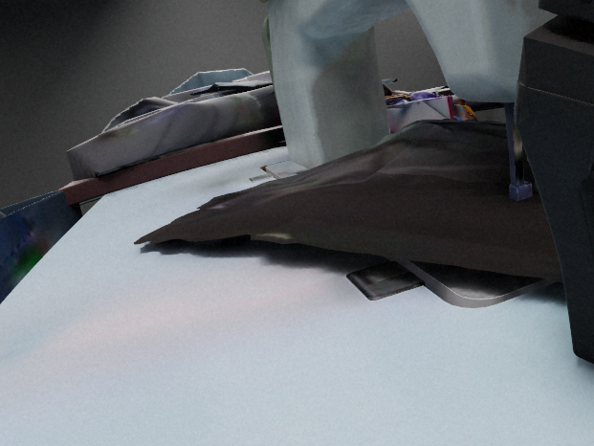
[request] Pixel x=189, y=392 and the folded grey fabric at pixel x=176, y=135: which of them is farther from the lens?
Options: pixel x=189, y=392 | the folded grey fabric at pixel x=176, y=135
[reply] the folded grey fabric at pixel x=176, y=135
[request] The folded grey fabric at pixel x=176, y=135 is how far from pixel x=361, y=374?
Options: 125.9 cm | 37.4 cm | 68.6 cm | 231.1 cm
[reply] 68.6 cm
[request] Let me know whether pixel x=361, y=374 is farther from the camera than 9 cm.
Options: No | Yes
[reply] Yes
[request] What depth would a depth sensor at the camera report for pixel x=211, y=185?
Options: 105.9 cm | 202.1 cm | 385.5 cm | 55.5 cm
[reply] 55.5 cm
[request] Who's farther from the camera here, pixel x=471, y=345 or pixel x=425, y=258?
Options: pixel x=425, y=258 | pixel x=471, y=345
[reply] pixel x=425, y=258
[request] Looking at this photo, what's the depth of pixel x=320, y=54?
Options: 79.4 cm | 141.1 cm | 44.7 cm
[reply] 44.7 cm
